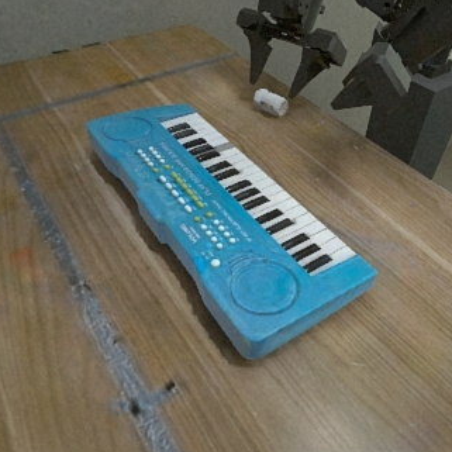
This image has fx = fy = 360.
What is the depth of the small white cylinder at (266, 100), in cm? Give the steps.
Physical size: about 5.9 cm
Endpoints: (255, 96), (286, 109)
Size in pixels = sqrt((286 - 255)^2 + (109 - 96)^2) = 34 px
Depth = focal length * physical size / size in pixels = 360 * 5.9 / 34 = 62.5 cm
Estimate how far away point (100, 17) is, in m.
0.780
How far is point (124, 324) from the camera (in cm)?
36.7
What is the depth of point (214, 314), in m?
0.343
